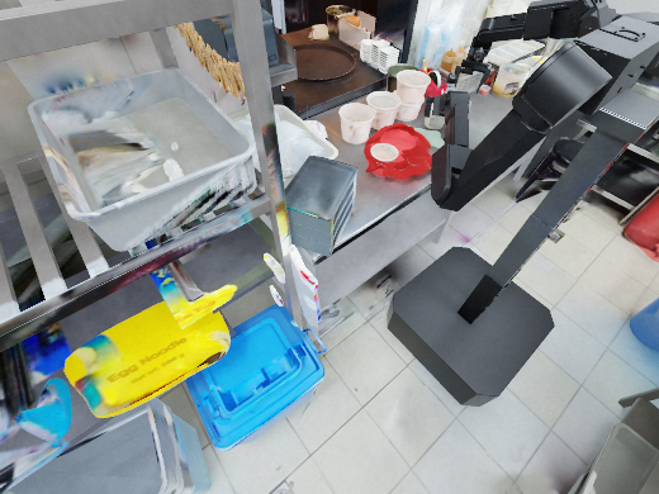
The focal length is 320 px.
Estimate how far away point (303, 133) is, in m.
1.106
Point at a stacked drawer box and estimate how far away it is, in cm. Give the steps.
Location: (333, 186)
Edge pixels: (303, 248), (332, 159)
Size in the image = √((332 - 303)² + (248 - 159)²) = 94 px
Actual size ≈ 27.9 cm
Depth = focal length · actual size / size in the image = 320 · 27.9 / 94 = 95.0 cm
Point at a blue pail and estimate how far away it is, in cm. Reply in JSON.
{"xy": [657, 329], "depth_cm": 163.2}
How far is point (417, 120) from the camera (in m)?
1.412
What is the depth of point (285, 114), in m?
1.223
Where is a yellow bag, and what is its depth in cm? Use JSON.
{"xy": [127, 373], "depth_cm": 86.5}
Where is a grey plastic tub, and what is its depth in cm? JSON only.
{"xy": [83, 138], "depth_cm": 77.9}
